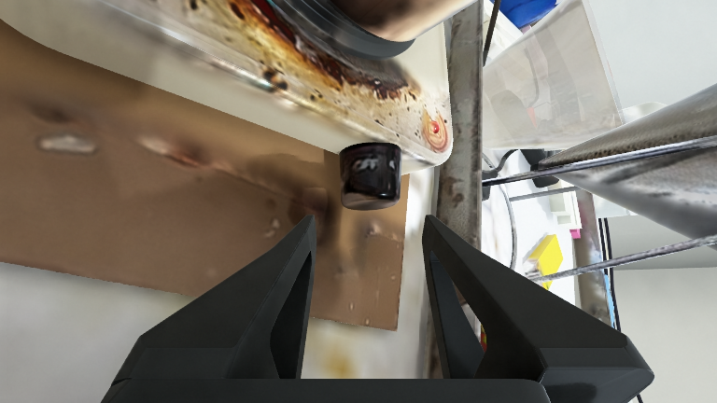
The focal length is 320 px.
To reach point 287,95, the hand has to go left.
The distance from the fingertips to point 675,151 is 17 cm.
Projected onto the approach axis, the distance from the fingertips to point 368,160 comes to 3 cm.
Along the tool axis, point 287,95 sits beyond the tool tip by 2 cm.
